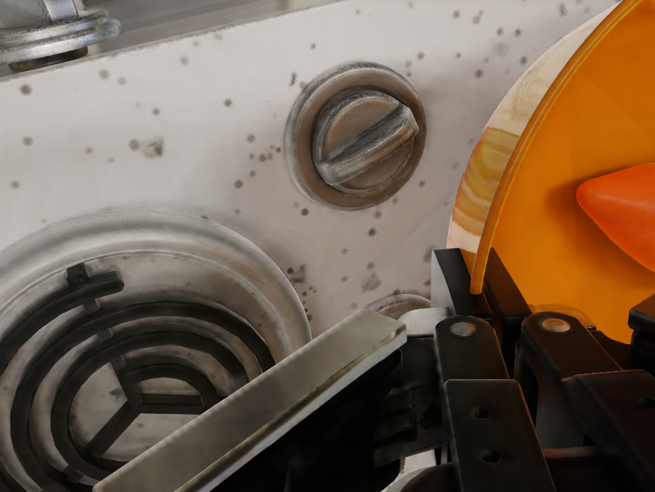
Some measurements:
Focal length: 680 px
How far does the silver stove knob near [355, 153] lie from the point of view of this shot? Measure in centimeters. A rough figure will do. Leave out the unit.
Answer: 23
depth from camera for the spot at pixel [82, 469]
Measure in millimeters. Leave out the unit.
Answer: 229
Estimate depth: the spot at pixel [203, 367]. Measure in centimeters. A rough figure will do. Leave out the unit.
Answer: 25
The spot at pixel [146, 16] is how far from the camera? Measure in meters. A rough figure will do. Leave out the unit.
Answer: 0.38
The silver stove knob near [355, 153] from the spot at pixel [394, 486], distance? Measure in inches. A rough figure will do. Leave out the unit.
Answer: 7
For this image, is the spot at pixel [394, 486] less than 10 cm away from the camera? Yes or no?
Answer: no
